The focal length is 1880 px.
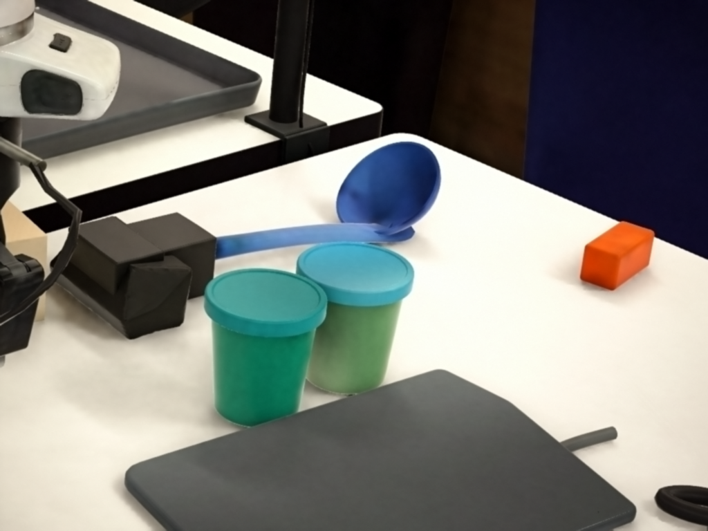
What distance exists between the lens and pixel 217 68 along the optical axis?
5.304ft

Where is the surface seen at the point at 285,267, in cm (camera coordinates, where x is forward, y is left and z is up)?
(132.0, 4.8, -0.2)

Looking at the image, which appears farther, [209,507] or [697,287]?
[697,287]

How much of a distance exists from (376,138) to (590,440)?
1.645 feet

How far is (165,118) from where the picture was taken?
1.505m

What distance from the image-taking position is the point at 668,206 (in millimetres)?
2782

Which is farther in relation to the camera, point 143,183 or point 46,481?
point 143,183

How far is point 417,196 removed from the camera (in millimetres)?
1399

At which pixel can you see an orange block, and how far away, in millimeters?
(607, 259), 1329 millimeters

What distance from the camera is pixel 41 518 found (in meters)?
1.006

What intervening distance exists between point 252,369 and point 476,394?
0.501 feet

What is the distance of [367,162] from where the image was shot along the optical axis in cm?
141.6

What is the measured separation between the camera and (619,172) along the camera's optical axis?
9.293ft

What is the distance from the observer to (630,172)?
281.7cm

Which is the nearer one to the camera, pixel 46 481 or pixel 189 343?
pixel 46 481

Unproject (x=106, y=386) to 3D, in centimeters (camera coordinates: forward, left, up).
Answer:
(114.3, 15.0, -7.4)

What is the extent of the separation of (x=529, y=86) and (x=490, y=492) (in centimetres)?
192.5

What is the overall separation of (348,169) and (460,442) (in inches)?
17.25
